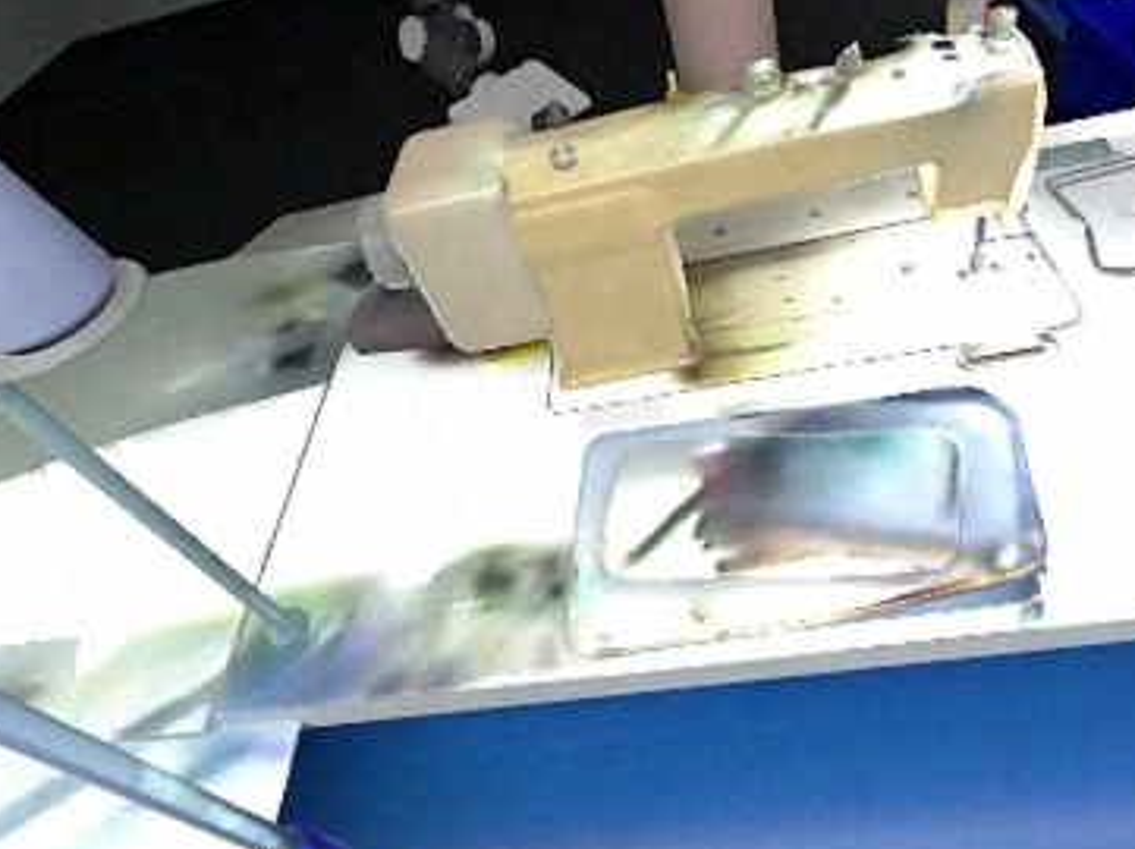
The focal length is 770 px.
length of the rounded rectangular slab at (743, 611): 333 mm
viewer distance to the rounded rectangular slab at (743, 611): 528 mm
